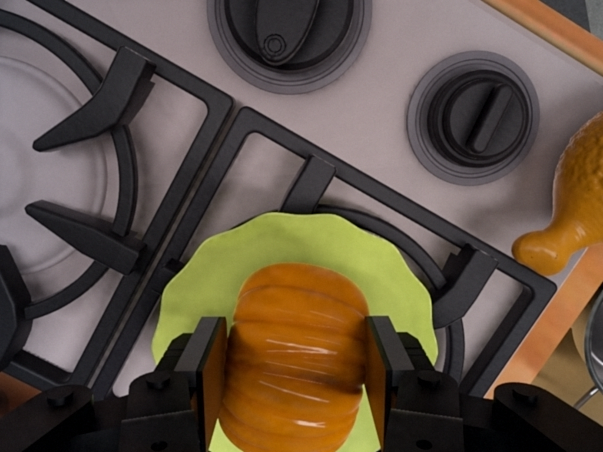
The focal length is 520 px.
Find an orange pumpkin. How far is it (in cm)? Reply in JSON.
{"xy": [302, 346], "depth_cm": 14.1}
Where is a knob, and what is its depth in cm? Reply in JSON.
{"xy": [490, 98], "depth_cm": 18.6}
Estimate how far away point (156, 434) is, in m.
0.083
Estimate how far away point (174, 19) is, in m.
0.201
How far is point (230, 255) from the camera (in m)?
0.187
